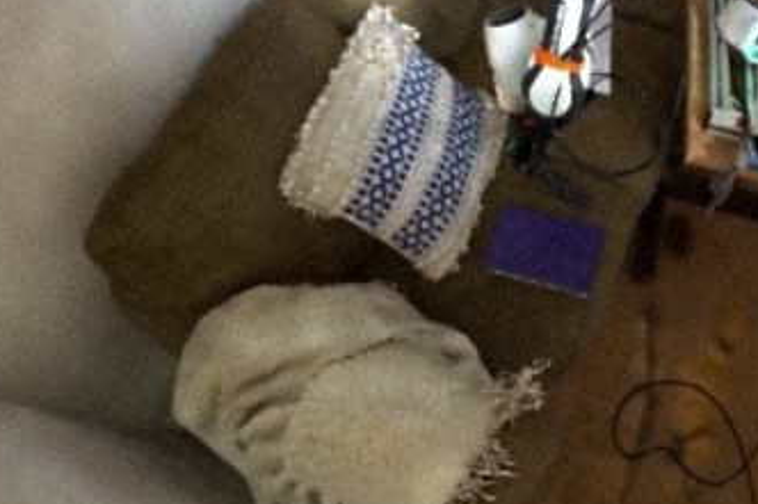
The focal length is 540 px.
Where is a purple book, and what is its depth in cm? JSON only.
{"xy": [571, 261], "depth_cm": 104.8}
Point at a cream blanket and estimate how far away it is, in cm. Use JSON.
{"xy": [357, 386], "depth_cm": 82.4}
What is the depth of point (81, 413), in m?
1.16
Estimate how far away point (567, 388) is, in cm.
142.5
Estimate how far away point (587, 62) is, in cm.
74.6
